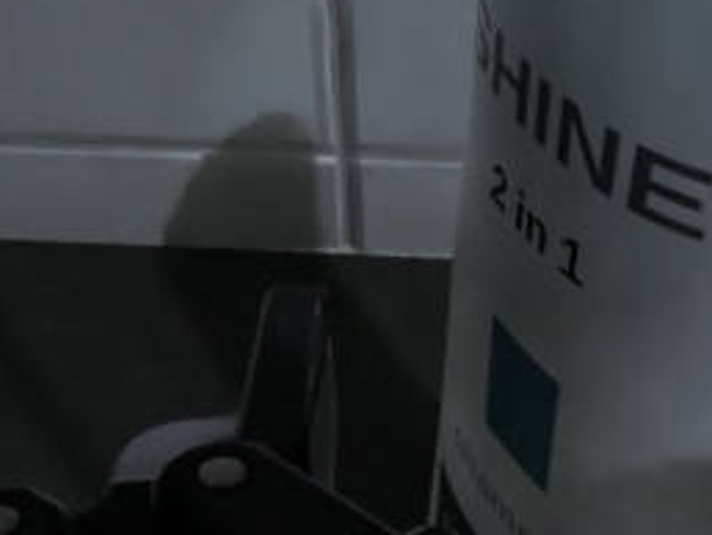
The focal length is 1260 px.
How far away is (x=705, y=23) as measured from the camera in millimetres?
108

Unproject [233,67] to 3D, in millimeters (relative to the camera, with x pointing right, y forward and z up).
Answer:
(-29, 299, 48)

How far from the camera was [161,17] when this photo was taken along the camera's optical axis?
0.955 feet

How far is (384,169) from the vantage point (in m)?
0.318

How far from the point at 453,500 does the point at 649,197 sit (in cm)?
9.0

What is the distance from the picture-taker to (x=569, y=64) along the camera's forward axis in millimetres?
123

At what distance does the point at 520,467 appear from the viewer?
16.9cm

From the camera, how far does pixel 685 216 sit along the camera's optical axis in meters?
0.122

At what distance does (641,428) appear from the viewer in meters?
0.143

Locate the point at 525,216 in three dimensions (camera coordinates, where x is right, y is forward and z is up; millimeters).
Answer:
(19, 142, 6)

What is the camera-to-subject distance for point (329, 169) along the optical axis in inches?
12.58

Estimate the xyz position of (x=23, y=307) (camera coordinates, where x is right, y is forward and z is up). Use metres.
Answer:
(-0.085, 0.329, -0.010)

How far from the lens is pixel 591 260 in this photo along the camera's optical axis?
13.4 cm
